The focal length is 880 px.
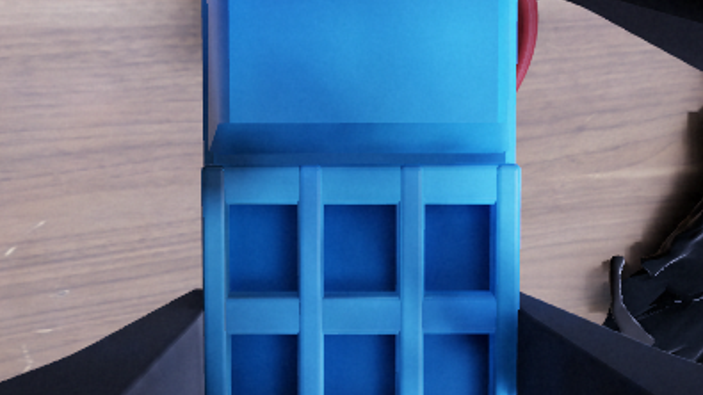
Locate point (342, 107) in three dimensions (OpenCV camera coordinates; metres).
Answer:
(-0.001, -0.008, 0.081)

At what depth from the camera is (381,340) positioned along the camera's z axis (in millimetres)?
91

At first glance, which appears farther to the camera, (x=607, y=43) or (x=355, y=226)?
(x=607, y=43)

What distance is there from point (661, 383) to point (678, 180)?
18.56 inches

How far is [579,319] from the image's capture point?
83 mm

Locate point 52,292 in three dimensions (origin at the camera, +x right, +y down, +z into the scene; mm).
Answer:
(-133, 42, 387)

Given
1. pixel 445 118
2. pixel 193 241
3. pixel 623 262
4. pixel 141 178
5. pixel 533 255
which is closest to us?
pixel 445 118

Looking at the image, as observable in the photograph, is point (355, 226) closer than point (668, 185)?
Yes

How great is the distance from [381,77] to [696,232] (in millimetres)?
448

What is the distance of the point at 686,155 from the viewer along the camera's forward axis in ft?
1.608

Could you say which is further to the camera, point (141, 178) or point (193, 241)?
point (193, 241)

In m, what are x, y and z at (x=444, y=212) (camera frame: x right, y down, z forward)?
(0.009, 0.002, 0.090)

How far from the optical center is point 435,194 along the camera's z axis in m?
0.087

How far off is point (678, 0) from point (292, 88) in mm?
219

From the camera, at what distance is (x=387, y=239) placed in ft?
0.295

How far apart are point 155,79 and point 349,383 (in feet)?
0.866

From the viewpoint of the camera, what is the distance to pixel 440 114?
81 millimetres

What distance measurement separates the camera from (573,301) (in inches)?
21.49

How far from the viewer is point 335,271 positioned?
9.0 cm

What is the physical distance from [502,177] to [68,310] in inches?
13.62

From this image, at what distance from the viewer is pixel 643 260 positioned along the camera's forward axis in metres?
0.515

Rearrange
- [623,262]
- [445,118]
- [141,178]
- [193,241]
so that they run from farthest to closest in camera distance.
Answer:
[623,262]
[193,241]
[141,178]
[445,118]

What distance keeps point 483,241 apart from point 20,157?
284 mm
